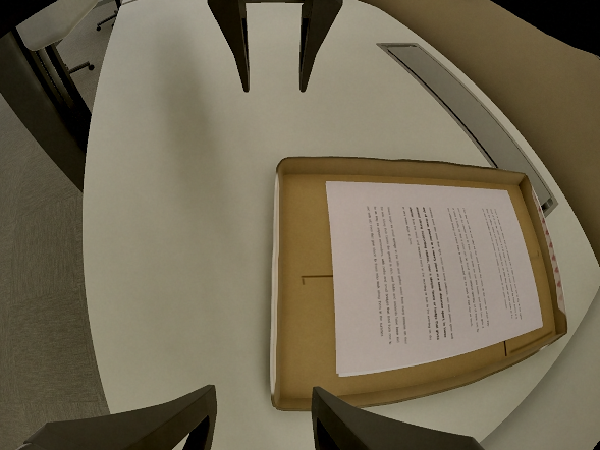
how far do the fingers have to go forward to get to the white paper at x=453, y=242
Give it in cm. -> About 18.5 cm.
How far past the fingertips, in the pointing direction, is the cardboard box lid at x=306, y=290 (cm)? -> About 16.6 cm.
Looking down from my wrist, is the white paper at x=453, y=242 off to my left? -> No.
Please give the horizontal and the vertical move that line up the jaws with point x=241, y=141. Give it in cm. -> 3.9 cm to the left; 18.0 cm up.
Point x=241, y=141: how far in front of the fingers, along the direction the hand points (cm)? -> About 26.3 cm.
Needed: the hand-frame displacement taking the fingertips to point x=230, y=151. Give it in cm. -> 5.3 cm to the left; 16.4 cm up; 25.5 cm forward.
